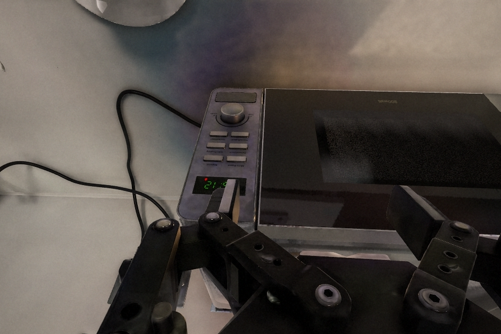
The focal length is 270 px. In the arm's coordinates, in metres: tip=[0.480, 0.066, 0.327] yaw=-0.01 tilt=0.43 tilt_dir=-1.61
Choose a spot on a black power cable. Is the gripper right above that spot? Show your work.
Black power cable: pixel (159, 101)
Going straight down, the gripper lands at: (292, 20)
Offset right in the picture ≈ -0.212 m
Offset up in the picture ≈ -0.127 m
Picture right, in the arm's axes = (cos(yaw), sin(yaw)) = (cos(-0.01), sin(-0.01)) = (1.000, -0.010)
Picture up, in the arm's axes = (-sin(yaw), cos(yaw)) = (0.010, 1.000)
Move = offset right × picture right + offset up × picture up = -0.212 × (1.000, -0.010) + (-0.127) × (0.010, 1.000) = (-0.213, -0.125) m
Target = tip + move = (0.480, 0.066) + (-0.213, -0.125) = (0.267, -0.059) m
Length of the move = √((-0.213)² + (-0.125)²) = 0.247 m
Lined up (within 0.02 m)? 0.247 ≥ 0.02, so no
